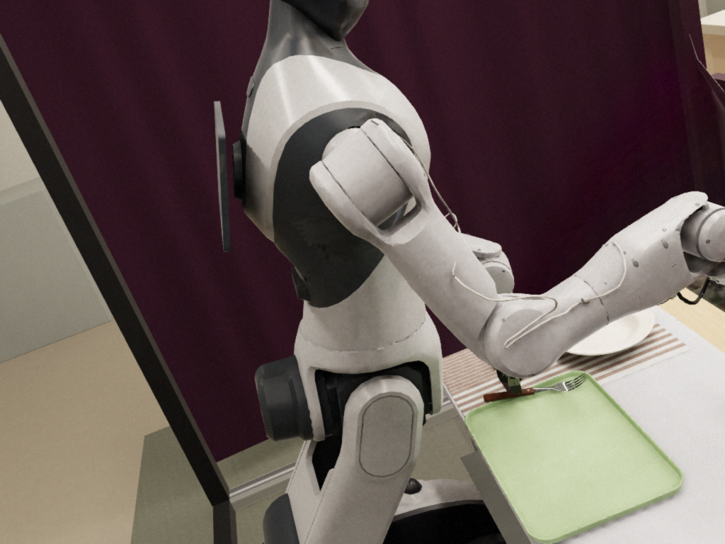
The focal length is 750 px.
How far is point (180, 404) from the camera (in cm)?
227.7
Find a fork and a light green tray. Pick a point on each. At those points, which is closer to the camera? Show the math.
Fork: at (495, 397), depth: about 148.1 cm
Light green tray: at (608, 456), depth: about 127.0 cm
Compare the depths: 127.0 < 148.1
Answer: light green tray
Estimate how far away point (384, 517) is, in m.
1.33
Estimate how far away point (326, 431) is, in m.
1.30
